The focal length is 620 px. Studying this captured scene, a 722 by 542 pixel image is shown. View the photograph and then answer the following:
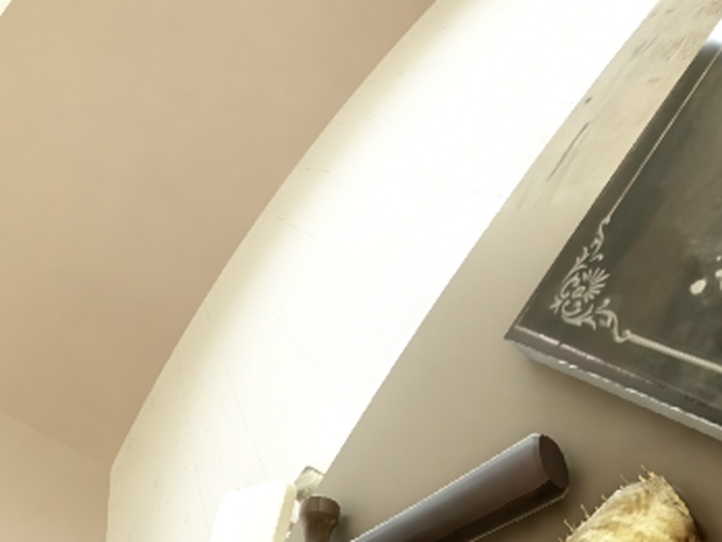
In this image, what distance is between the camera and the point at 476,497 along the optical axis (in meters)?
0.245

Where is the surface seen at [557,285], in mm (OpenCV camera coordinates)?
(94, 6, 290)

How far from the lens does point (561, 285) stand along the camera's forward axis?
0.287 m

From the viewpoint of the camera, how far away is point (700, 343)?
201 mm

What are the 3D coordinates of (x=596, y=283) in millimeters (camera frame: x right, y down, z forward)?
(106, 4, 268)

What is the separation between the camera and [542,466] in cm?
22.7

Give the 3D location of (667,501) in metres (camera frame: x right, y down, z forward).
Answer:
(0.101, 0.076, 0.179)

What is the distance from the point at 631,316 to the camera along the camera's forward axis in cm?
23.8

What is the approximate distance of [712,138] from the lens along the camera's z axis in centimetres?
26.1

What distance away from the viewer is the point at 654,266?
244mm

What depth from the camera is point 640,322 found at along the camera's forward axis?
23.2 centimetres

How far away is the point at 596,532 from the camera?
0.190m
